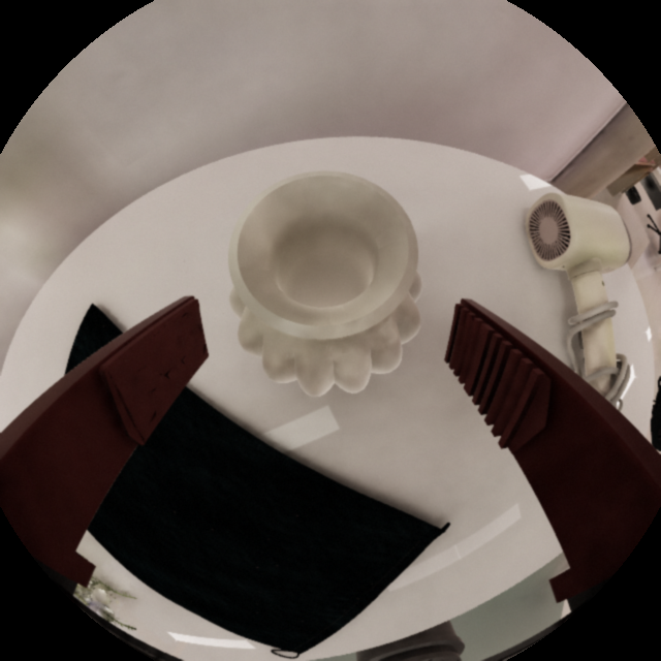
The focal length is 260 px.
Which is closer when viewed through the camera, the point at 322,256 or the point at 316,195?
the point at 316,195

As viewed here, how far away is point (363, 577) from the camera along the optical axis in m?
0.14

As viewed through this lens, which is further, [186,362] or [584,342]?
[584,342]

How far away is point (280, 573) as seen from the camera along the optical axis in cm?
13.4

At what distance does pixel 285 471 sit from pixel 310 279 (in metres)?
0.12

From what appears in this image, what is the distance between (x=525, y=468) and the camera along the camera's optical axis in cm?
3.8

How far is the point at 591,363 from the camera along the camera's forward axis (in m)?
0.13

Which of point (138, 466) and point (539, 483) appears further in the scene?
point (138, 466)

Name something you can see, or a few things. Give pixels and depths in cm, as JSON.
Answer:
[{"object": "white ribbed vase", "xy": [357, 303], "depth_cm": 4.5}, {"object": "black rectangular cloth", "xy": [291, 525], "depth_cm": 14.2}, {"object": "cream hair dryer", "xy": [599, 238], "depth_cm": 11.6}]

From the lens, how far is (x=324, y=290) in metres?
0.12

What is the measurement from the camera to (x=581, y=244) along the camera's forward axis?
0.396 ft

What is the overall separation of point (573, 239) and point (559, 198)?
0.114 feet

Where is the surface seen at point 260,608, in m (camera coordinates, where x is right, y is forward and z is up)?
(-0.061, 0.125, -0.245)

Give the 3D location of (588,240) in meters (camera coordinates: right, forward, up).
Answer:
(0.198, 0.118, 0.070)

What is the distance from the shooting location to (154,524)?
0.450 ft

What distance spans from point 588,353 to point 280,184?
0.25 metres

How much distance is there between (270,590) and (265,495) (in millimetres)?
103

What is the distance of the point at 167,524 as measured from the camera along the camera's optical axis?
5.43 inches
